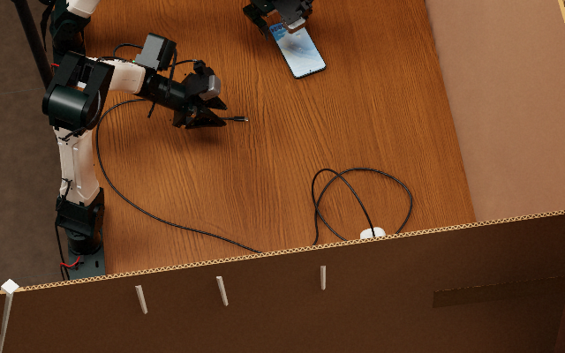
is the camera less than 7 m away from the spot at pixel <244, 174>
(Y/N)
Y
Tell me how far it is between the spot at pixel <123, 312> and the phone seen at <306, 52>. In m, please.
Best guess: 1.25 m.
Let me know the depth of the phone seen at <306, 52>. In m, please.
Looks like 3.26 m.
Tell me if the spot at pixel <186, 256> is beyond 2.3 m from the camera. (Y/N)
Y
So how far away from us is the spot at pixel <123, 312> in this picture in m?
The spot at pixel <123, 312> sits about 2.13 m away.
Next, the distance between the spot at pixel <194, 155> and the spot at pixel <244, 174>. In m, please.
That's roughly 0.11 m.
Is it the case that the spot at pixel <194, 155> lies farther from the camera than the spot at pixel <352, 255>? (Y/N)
Y
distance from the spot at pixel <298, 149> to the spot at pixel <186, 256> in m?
About 0.34 m.
